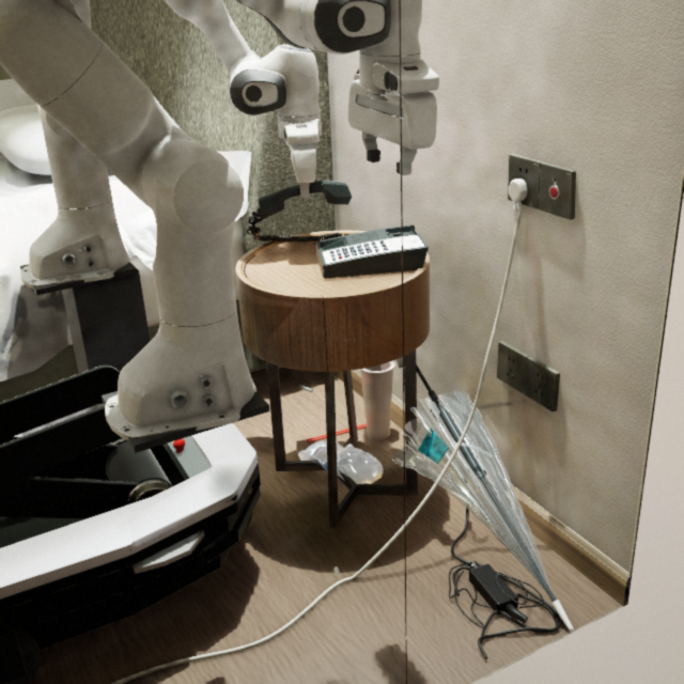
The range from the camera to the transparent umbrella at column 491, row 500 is 5.5 ft.
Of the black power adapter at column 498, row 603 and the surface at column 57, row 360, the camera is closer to the black power adapter at column 498, row 603.
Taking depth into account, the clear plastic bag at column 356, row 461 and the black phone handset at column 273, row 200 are 2.1 ft apart.
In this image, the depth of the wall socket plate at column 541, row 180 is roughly 4.9 ft.
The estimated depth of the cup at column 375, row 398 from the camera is 6.8 ft.
